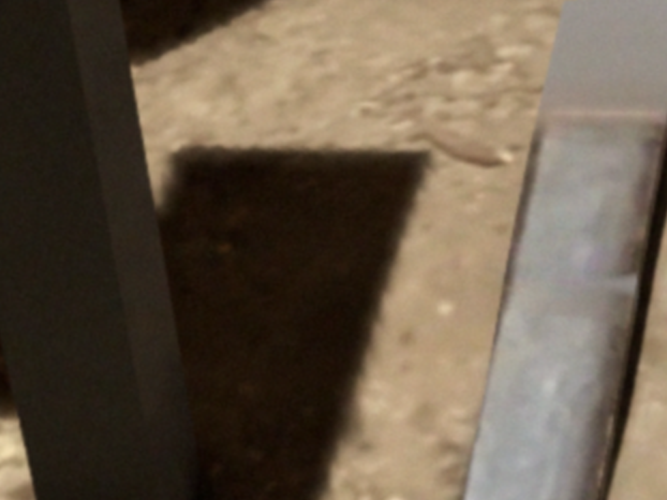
Find the real distance, not the image one, between the grey bar at (x=558, y=288) and the surface at (x=507, y=376). Answer: 0.05 m
Depth of the grey bar at (x=558, y=288) from the viewer? Answer: 1.24 m
checking depth order, the surface at (x=58, y=346) or the surface at (x=635, y=71) nearer the camera? Answer: the surface at (x=58, y=346)
Estimate how far from the lens the surface at (x=507, y=376) is. Answer: 1.21 m
